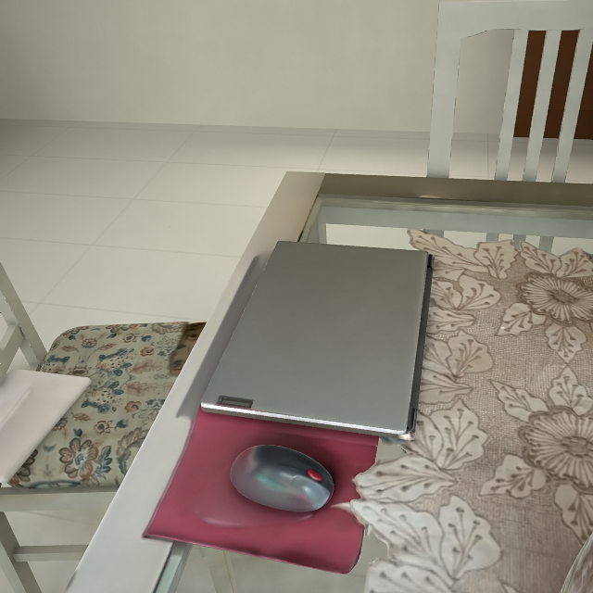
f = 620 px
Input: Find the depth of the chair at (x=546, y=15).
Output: 104.4cm
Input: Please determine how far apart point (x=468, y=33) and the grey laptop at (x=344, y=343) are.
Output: 63.1cm
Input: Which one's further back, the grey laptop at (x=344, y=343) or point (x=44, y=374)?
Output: point (x=44, y=374)
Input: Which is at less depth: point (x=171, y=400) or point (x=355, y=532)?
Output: point (x=355, y=532)
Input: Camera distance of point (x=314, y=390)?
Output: 75.3cm
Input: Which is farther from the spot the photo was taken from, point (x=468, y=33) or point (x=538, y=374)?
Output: point (x=468, y=33)
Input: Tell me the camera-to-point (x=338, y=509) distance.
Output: 63.9cm
